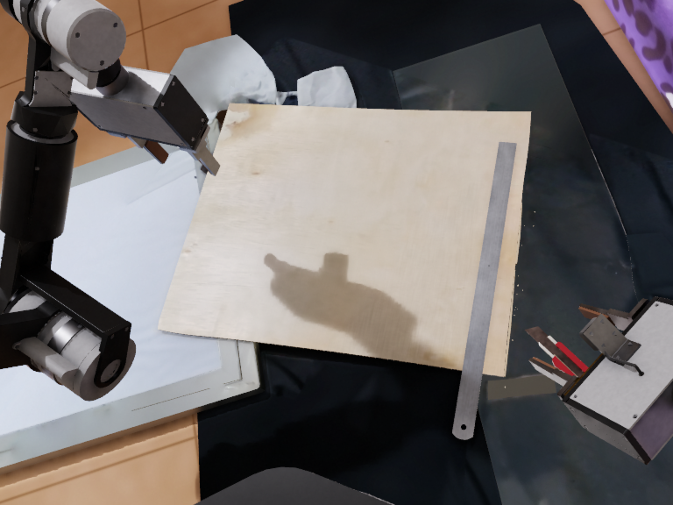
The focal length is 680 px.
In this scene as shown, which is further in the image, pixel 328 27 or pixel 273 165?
pixel 328 27

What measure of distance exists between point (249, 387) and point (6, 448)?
379 mm

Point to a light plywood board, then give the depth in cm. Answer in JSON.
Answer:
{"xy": [351, 233], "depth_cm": 100.3}

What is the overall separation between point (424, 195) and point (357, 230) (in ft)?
0.369

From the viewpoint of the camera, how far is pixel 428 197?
39.24 inches

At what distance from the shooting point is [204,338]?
100.2 cm

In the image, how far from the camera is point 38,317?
0.707 metres

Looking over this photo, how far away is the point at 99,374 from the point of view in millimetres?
715

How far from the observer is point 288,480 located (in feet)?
1.873

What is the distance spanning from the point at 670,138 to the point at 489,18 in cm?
36.9

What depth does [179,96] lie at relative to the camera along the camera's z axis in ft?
2.437

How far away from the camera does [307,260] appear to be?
1.004 m

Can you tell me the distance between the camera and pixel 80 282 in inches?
43.46

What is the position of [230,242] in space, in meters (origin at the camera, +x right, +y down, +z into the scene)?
(-0.162, -0.015, 1.053)

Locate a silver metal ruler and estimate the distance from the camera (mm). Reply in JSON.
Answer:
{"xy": [498, 212], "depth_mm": 960}

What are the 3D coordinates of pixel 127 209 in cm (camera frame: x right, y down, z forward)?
(-34.5, -7.0, 113.9)

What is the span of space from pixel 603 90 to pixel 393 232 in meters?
0.388

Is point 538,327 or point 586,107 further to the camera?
point 586,107

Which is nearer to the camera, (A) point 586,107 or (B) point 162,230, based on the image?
(A) point 586,107
